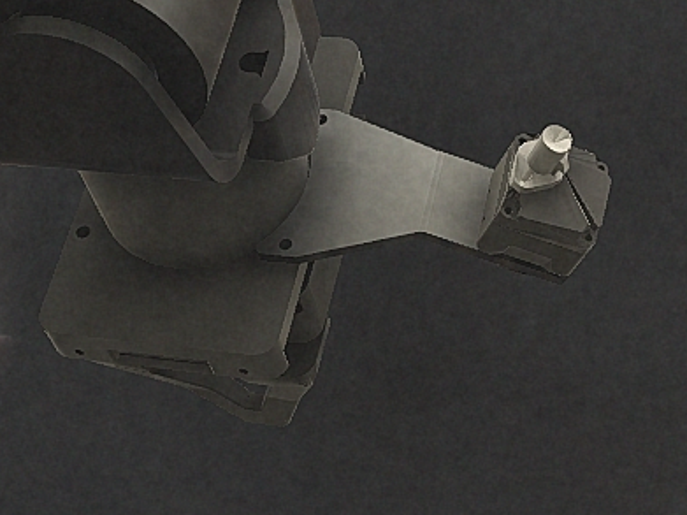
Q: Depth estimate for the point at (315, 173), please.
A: 41.9 cm.
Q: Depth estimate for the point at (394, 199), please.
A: 41.0 cm.
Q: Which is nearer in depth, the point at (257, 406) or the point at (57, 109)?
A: The point at (57, 109).
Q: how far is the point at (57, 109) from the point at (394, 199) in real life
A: 9.8 cm.
